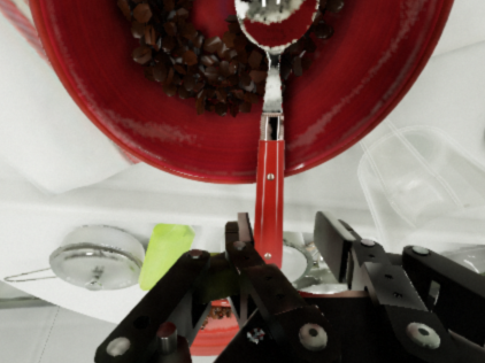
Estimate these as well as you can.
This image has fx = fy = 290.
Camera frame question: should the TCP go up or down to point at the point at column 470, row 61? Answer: up
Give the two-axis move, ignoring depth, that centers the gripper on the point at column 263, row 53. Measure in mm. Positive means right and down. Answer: -9, -98
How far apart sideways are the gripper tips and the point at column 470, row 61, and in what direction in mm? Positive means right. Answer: 125
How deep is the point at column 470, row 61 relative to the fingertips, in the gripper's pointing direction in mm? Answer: 45
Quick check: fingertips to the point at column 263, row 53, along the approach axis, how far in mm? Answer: 35
